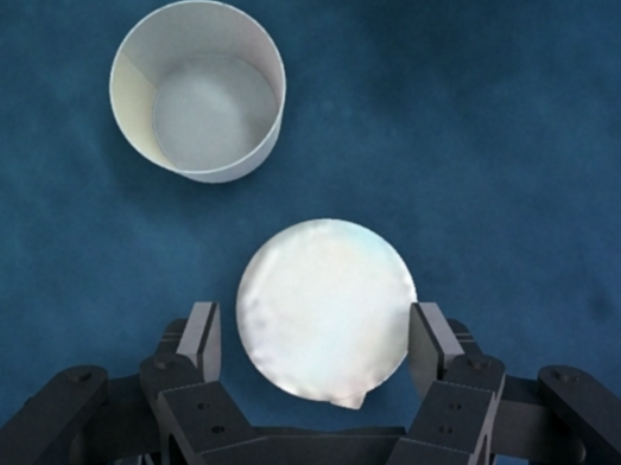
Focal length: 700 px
- point-to-point distance the white round container near (201,67)–the point at (481,224): 11.8 centimeters
- measured depth of the point at (348,77): 25.9 centimeters
- the white round container near (201,67) depth (from camera): 25.6 centimeters
- proximity winner the point at (468,369) vs the point at (50,205): The point at (468,369)
- camera depth of the point at (112,278): 25.4 centimeters
- lens-to-point at (130,159) distance: 25.6 centimeters
